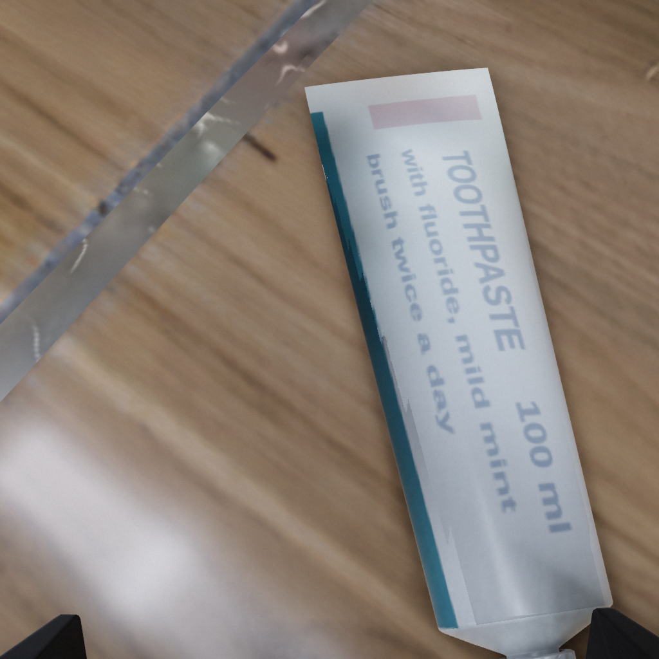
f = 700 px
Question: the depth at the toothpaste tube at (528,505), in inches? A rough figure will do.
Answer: 6 in

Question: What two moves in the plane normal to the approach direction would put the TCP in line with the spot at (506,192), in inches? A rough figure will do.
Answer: Right: 2 in, up: 2 in

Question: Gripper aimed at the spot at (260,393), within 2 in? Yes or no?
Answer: Yes

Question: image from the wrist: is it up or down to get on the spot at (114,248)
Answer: Up

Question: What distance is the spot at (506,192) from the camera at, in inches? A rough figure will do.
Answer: 8 in

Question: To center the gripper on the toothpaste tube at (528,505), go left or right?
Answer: Right

